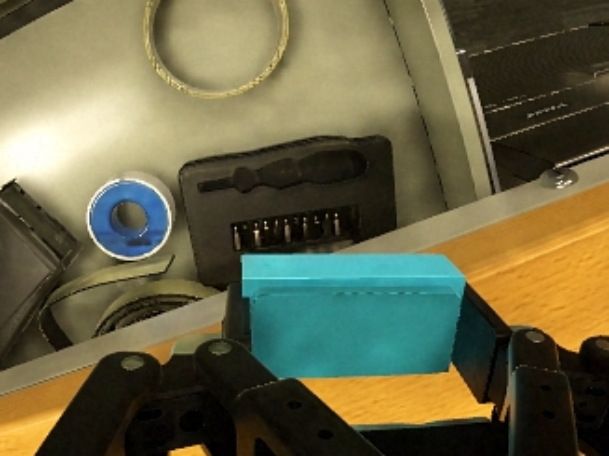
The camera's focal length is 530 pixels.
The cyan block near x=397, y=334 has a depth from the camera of 14.5 cm.
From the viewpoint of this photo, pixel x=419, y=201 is 35.3 cm away.
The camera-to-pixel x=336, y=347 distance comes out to 14.4 cm.
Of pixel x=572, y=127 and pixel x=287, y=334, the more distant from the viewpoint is pixel x=572, y=127.
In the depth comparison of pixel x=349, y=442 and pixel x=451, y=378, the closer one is pixel x=349, y=442.
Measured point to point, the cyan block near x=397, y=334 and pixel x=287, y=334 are 3.1 cm apart.
